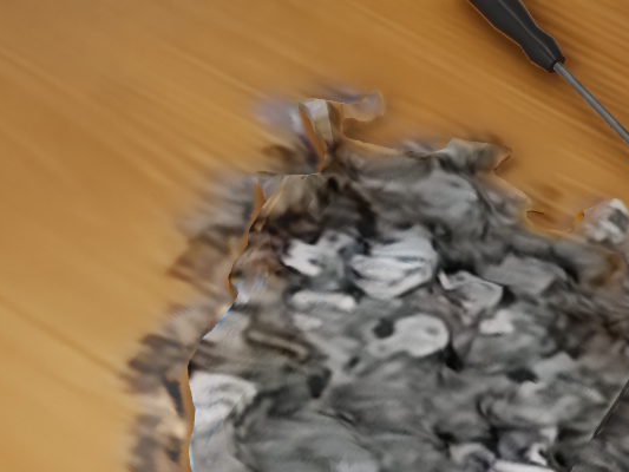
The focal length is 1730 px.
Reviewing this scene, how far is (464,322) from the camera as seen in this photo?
0.43 m

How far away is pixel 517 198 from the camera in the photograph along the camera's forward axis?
45.3 centimetres

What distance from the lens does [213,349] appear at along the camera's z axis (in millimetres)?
433

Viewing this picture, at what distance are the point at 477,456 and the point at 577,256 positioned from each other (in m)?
0.06

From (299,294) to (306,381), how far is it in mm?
24

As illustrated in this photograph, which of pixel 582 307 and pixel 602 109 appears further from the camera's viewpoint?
pixel 602 109

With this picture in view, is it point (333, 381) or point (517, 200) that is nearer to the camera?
point (333, 381)

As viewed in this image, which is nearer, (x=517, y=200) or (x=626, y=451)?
(x=626, y=451)

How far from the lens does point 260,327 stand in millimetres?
432

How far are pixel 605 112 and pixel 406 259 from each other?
0.230 feet

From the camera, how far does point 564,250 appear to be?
1.452 ft

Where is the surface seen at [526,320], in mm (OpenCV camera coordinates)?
(52, 21, 425)

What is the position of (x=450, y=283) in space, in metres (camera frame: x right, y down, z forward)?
(0.034, 0.012, 0.437)

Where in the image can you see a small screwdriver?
(529, 33)

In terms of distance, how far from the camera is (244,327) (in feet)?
1.42

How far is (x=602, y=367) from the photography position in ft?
1.38

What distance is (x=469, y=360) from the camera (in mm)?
428

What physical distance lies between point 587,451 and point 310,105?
12.1cm
